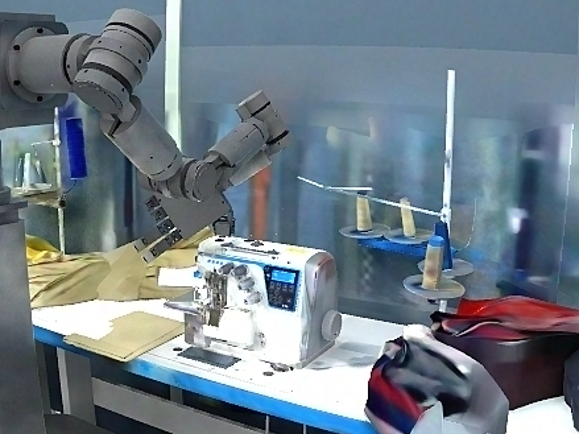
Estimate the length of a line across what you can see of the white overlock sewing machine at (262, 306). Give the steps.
Physical size ~ 26.1 cm
Edge pixels: (254, 358), (272, 242)
Size in pixels = sqrt((272 - 254)**2 + (358 - 242)**2) = 117 px
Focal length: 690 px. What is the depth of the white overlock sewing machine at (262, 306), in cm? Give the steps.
Distance = focal length * physical size / size in pixels = 690 * 26.1 / 117 = 153.9 cm
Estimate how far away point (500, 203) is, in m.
1.631
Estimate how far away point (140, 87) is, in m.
2.074
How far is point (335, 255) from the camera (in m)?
1.864
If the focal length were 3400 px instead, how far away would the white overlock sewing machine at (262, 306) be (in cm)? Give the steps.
Distance = focal length * physical size / size in pixels = 3400 * 26.1 / 117 = 758.5 cm
